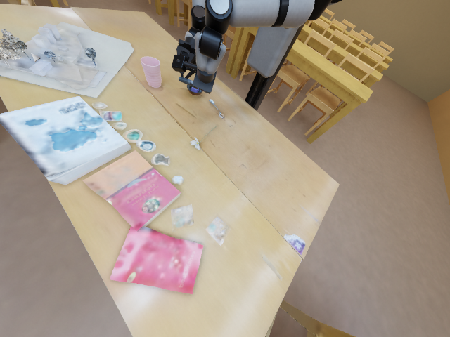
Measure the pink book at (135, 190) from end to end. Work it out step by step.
Actual size ~ 22.6 cm
Edge pixels: (109, 165), (160, 213)
Size in the image = sqrt((160 - 109)**2 + (213 - 165)**2) = 70 px
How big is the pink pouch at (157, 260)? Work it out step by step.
Actual size ~ 20.6 cm
Edge pixels: (120, 251), (198, 270)
Size in the image = sqrt((198 - 120)**2 + (270 - 251)**2) = 80 px
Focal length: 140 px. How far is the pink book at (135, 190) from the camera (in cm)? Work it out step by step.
Depth = focal length * actual size / size in the image = 140 * 22.6 / 70 = 45.2 cm
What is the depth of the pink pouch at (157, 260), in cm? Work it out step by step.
Depth = focal length * actual size / size in the image = 140 * 20.6 / 80 = 36.0 cm
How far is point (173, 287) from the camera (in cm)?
34.3
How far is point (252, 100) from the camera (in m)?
1.067
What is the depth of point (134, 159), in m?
0.468
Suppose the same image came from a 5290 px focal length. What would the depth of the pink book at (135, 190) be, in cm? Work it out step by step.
Depth = focal length * actual size / size in the image = 5290 * 22.6 / 70 = 1707.9 cm
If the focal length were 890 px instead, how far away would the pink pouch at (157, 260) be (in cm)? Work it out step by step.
Depth = focal length * actual size / size in the image = 890 * 20.6 / 80 = 229.2 cm
